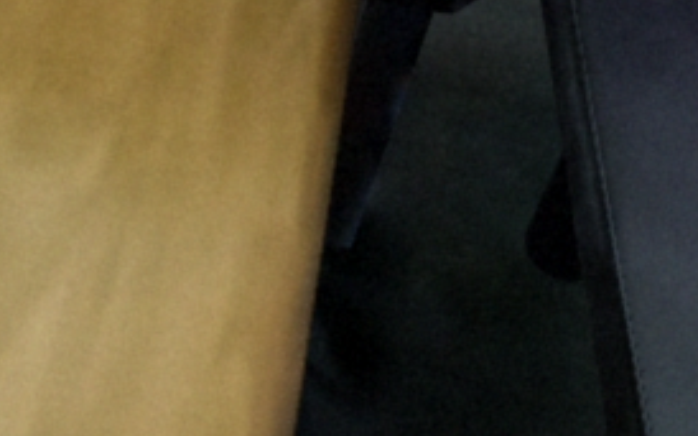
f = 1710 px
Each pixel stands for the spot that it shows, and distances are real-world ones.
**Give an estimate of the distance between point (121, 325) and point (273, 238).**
0.035 m

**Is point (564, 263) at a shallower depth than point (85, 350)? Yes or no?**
No

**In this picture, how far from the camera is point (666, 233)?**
0.324 m

